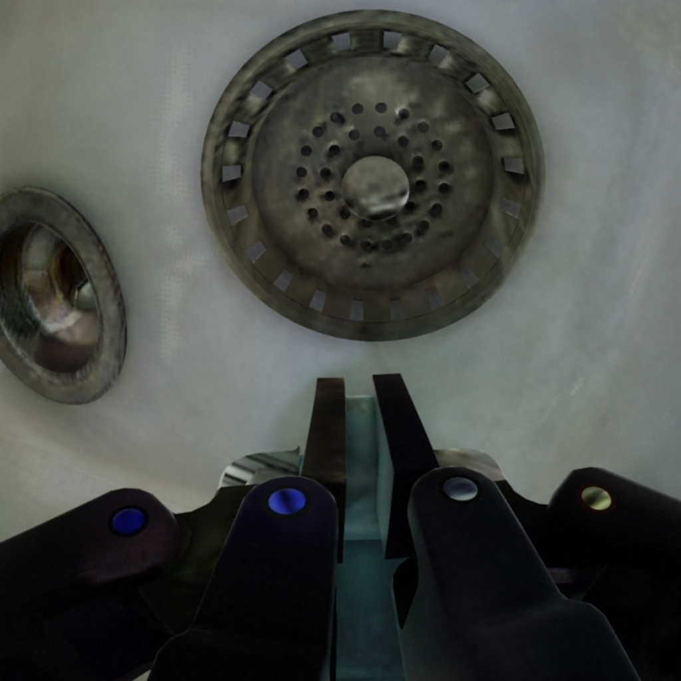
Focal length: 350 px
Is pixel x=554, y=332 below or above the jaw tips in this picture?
Above.
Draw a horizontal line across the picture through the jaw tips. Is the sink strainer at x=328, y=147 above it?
Yes.
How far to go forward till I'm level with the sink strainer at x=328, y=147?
Roughly 2 cm.
